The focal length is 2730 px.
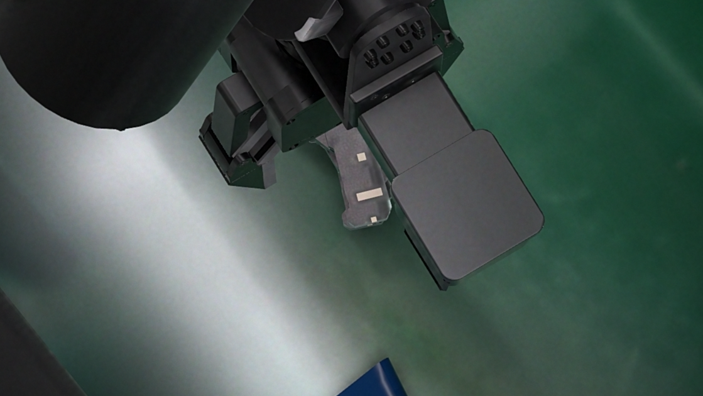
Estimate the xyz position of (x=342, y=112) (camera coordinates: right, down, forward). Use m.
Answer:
(-0.004, -0.033, 1.066)

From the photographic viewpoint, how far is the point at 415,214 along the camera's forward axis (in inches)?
41.02

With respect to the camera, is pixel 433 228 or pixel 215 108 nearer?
pixel 433 228

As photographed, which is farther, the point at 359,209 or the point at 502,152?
the point at 359,209

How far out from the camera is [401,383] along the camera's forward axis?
4.057 ft

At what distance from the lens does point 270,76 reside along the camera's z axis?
110.0cm

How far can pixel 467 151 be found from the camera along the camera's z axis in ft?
3.437

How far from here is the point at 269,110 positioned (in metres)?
1.104

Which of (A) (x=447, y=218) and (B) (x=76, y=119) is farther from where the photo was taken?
(A) (x=447, y=218)

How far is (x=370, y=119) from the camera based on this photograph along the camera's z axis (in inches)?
41.30

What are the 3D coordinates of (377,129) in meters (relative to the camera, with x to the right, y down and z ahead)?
(0.010, -0.026, 1.048)

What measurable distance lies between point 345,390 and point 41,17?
0.340 meters

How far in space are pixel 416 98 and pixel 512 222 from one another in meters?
0.061

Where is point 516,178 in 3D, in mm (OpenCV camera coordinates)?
(63, -8, 1046)

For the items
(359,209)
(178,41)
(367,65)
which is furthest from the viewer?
(359,209)

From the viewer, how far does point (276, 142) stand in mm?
1163

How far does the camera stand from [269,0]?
100.1 cm

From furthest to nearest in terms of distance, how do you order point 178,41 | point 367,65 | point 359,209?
1. point 359,209
2. point 367,65
3. point 178,41

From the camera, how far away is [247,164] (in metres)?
1.168

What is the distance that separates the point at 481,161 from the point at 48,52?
186 millimetres

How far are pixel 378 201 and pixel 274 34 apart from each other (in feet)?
0.803

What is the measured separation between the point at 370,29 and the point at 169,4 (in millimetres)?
104

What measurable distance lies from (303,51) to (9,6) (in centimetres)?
14.9
